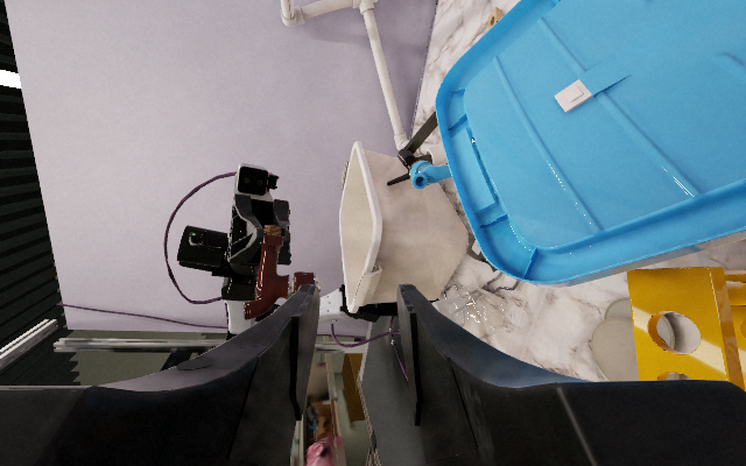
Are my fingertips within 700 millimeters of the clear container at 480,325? Yep
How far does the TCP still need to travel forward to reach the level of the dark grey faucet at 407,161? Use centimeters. 39 centimeters
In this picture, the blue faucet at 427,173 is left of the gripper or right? Right
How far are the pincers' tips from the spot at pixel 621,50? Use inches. 9 inches
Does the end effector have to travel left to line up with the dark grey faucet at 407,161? Nope
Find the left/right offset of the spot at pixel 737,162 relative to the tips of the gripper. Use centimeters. Right: 17 centimeters
